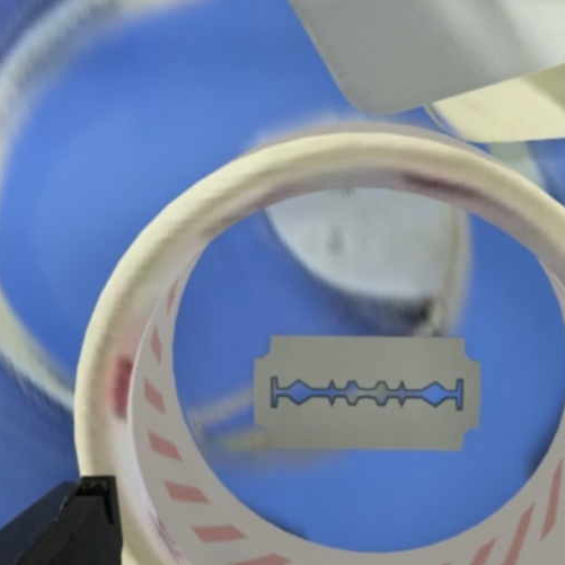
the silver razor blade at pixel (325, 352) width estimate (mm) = 21
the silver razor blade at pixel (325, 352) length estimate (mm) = 41
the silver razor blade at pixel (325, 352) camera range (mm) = 172
